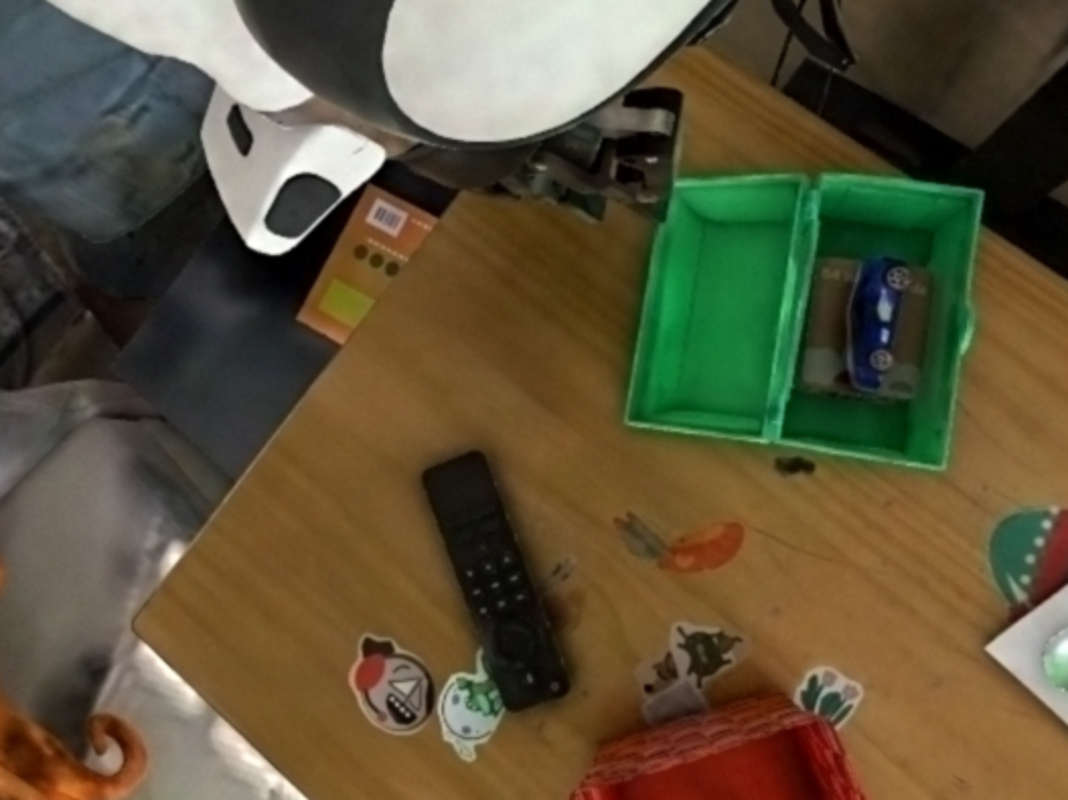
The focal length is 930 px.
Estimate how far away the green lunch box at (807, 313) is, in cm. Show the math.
True size: about 14.8 cm
Edge pixels: (788, 445), (828, 172)
Size in the image = sqrt((828 - 788)^2 + (445 - 172)^2) = 276 px
Distance = focal length * true size / size in the image = 930 * 14.8 / 276 = 49.9 cm
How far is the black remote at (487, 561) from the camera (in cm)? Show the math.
True size: about 15.0 cm
Edge pixels: (449, 459), (541, 704)
Size in the image = sqrt((541 - 449)^2 + (704 - 459)^2) = 262 px
Distance = focal length * true size / size in the image = 930 * 15.0 / 262 = 53.2 cm
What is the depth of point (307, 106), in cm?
29.3
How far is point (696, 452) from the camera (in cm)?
53.2
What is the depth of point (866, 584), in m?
0.51
